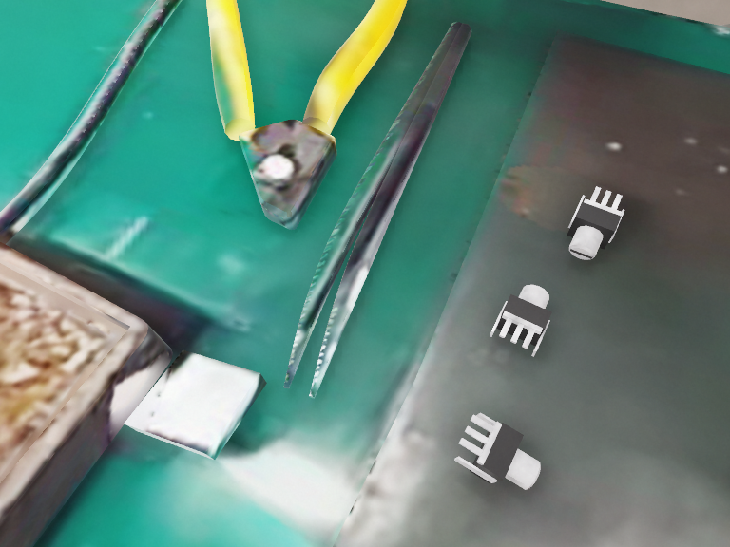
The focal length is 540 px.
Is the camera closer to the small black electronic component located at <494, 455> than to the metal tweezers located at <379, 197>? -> yes
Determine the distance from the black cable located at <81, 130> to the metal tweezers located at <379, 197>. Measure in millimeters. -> It comes to 96 mm.
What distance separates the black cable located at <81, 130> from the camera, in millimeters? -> 166 mm.
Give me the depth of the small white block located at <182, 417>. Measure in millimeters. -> The small white block located at <182, 417> sits about 118 mm away.
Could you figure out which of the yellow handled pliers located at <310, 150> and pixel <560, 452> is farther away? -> The more distant is the yellow handled pliers located at <310, 150>.
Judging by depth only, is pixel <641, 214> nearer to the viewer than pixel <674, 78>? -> yes
